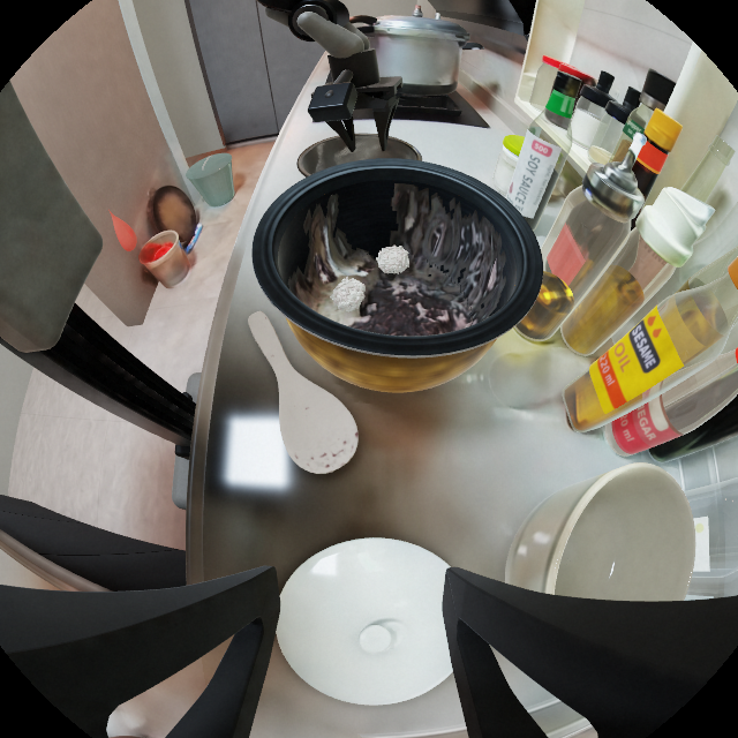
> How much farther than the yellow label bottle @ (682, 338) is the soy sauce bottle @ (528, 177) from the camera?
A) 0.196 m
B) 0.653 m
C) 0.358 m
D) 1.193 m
A) 0.196 m
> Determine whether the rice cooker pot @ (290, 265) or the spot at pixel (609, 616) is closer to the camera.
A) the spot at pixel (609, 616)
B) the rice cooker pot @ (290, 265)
A) the spot at pixel (609, 616)
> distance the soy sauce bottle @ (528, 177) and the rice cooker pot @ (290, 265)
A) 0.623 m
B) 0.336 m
B) 0.336 m
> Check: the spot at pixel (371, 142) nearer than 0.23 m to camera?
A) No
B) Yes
A) No
